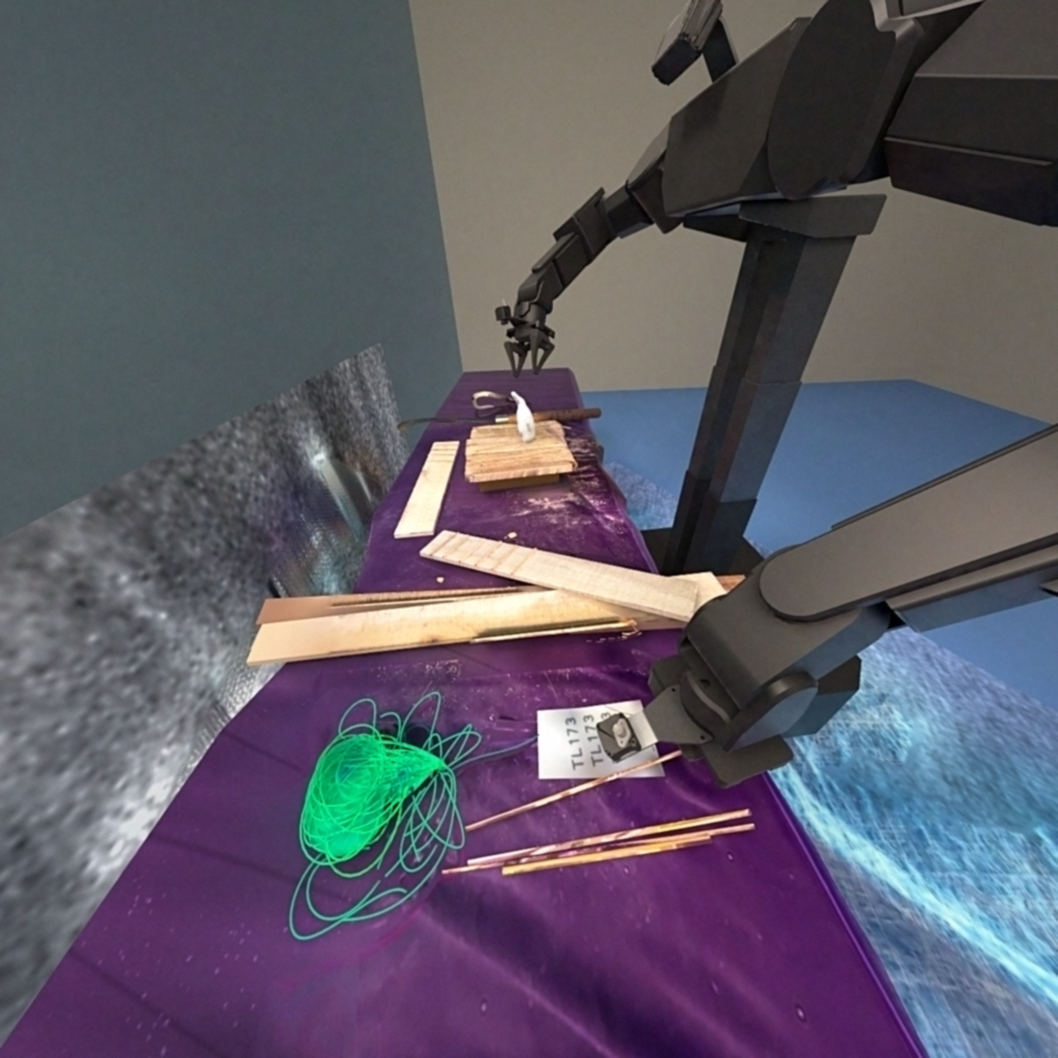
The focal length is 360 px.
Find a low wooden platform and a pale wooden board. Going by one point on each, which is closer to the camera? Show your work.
Low wooden platform: pixel (500, 480), depth ~ 79.5 cm
Pale wooden board: pixel (641, 587), depth ~ 49.5 cm
Comparison: 49.5 < 79.5
Closer to the camera: pale wooden board
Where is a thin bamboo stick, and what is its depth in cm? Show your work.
Position in the image: (584, 859)
Edges: (502, 871), (711, 839)
Size in the image = sqrt((711 - 502)**2 + (871 - 839)**2) = 211 px
Real size ~ 18.1 cm
Distance = focal length * real size / size in the image = 360 * 18.1 / 211 = 30.9 cm
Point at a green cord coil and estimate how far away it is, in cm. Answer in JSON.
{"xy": [364, 776], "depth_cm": 33.6}
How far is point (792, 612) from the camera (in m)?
0.207
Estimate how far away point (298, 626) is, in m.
0.500
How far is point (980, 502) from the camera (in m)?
0.165
